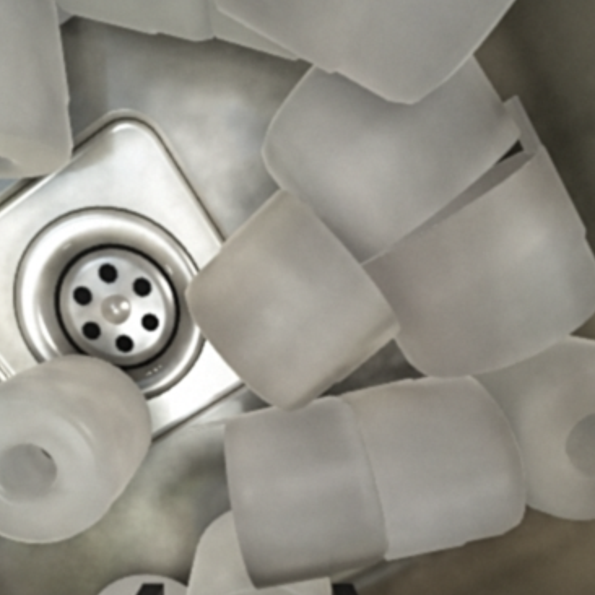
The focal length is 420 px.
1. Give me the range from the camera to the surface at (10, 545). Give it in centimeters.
14.6 cm
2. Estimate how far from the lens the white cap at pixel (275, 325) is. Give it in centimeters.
10.1 cm
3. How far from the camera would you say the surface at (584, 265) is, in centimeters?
10.6 cm
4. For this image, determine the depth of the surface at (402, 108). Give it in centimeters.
9.7 cm
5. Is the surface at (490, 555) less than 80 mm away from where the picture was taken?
no
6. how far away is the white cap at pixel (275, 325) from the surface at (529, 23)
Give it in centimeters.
9.9 cm
